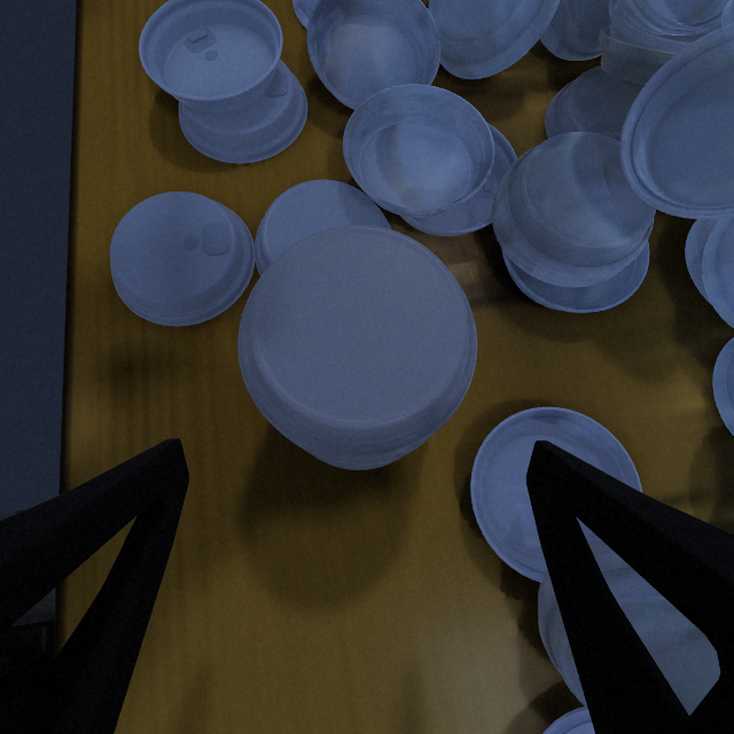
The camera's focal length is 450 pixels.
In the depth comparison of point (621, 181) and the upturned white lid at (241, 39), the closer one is point (621, 181).
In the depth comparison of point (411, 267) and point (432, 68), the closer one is point (411, 267).
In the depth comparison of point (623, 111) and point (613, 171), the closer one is point (613, 171).
